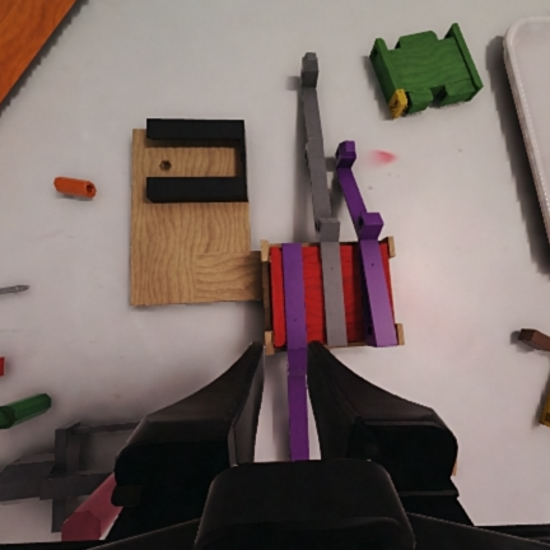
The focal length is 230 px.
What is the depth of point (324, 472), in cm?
2.5
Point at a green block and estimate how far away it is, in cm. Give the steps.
Pixel: (397, 69)
Opposite edges: (378, 80), (472, 58)
Span in pixels = sqrt((472 - 378)**2 + (80 - 58)**2) = 97 px
Physical span ~ 8.8 cm
Depth = focal length * physical span / span in pixels = 230 * 8.8 / 97 = 20.9 cm
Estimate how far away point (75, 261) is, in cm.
17.9
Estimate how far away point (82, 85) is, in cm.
19.4
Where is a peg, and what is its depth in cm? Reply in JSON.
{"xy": [36, 408], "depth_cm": 15.6}
